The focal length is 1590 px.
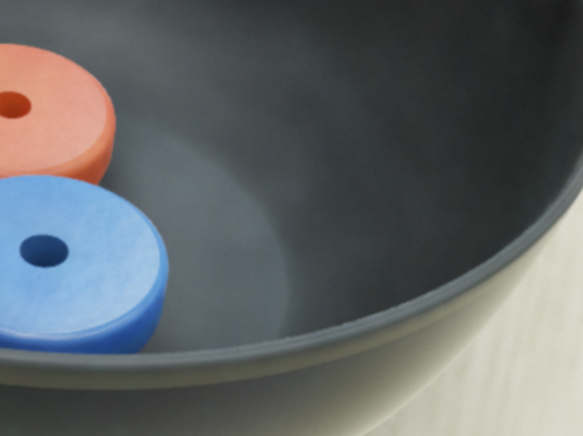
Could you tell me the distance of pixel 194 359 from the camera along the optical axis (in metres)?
0.183

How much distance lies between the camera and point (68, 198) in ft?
0.813

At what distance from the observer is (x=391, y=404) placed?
8.63 inches

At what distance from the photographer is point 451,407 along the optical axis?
27.7 centimetres

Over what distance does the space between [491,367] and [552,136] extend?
49mm

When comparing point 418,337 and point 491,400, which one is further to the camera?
point 491,400

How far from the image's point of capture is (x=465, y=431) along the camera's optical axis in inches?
10.76

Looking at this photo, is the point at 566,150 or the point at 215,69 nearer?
the point at 566,150

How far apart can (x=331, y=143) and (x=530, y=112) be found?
5.1 cm

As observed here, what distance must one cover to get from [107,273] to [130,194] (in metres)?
0.066

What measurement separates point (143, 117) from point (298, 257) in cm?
4.8

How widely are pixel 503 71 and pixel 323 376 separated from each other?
0.339 feet

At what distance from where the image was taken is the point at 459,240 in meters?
0.276

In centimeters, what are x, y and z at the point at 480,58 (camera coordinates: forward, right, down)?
(28.8, 3.4, -2.9)

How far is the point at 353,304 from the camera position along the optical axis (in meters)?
0.282

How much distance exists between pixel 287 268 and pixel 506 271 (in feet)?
0.295

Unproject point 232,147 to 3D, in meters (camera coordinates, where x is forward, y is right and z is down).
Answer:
(0.314, -0.012, -0.014)

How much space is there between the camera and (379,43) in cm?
30.8

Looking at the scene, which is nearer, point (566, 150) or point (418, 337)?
point (418, 337)

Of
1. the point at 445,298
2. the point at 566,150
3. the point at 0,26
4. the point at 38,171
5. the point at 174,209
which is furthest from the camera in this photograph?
the point at 0,26

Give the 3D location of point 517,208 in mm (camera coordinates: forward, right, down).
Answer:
(263, 37, -2)

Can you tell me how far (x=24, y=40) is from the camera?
12.68 inches

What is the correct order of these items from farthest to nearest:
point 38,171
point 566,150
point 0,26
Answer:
point 0,26, point 38,171, point 566,150
